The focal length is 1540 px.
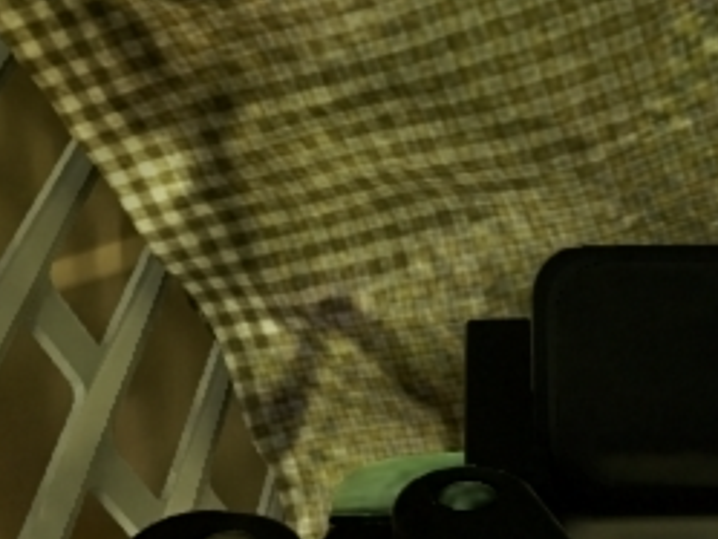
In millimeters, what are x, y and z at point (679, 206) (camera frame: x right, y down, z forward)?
(62, -12, 295)

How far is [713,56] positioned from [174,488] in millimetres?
145

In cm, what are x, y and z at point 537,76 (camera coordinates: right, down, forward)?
(3.3, -3.5, 27.9)

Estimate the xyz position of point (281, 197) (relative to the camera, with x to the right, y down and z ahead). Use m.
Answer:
(-0.016, -0.015, 0.314)

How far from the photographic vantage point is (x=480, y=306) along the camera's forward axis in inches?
12.28

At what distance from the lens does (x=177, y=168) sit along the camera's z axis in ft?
1.028

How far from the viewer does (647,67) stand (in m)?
0.276

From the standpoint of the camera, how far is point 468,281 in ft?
1.021

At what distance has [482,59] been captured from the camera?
10.95 inches

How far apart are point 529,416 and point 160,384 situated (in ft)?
0.995

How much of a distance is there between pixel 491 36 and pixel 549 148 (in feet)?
0.084

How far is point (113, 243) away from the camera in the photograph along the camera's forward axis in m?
0.406

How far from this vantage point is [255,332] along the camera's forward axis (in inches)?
13.29

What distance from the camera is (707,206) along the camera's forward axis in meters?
0.295

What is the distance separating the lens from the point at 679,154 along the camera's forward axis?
28.8cm

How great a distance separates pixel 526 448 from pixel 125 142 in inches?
7.54
